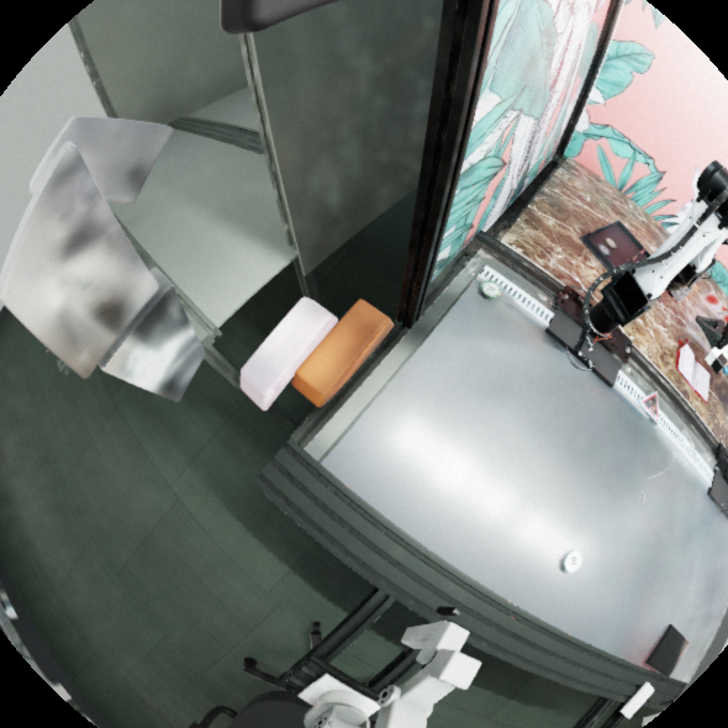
Q: Compute the depth of the red card holder at (685, 365) in camera coordinates. (in centimeters) A rough figure will do. Don't use digits.
A: Forty-seven centimetres.
Q: Compute the depth of the checkered chess box at (628, 242) in camera coordinates. (in centimeters) A rough figure will do. Don't use digits.
A: Sixty-three centimetres.
Q: Compute the depth of the orange-brown block at (360, 321) in camera coordinates. (in centimeters) A rough figure will do. Don't use digits.
A: Forty-six centimetres.
